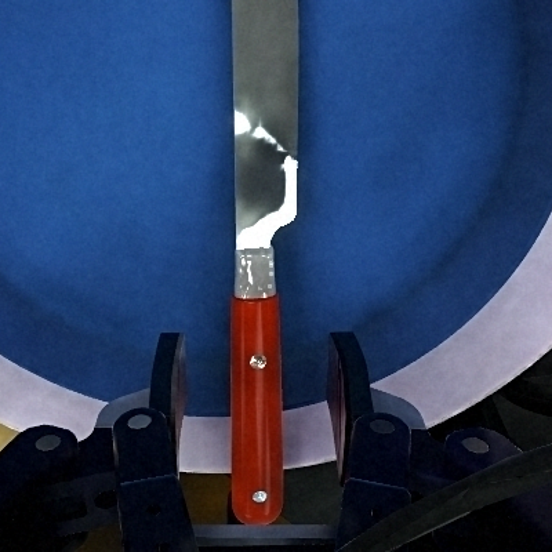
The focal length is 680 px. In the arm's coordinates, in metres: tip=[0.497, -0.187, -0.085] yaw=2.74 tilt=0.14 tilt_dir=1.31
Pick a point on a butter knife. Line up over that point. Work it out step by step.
Butter knife: at (269, 25)
Going straight down, the gripper lands at: (257, 354)
Gap right in the picture ≈ 0.003 m
Gap up in the picture ≈ 0.088 m
Picture right, in the arm's axes = (cos(yaw), sin(yaw)) = (cos(2.74), sin(2.74)) = (-0.920, 0.391)
Picture up, in the arm's axes = (-sin(yaw), cos(yaw)) = (-0.391, -0.920)
Move = gap right * picture right + gap up * picture up = 0.003 * (-0.920, 0.391) + 0.088 * (-0.391, -0.920) = (-0.037, -0.080) m
Target = tip + move = (0.497, -0.187) + (-0.037, -0.080) = (0.460, -0.267) m
Length of the move = sqrt((-0.037)^2 + (-0.080)^2) = 0.088 m
Lined up before the move (within 0.02 m)? 0.088 >= 0.02, so no
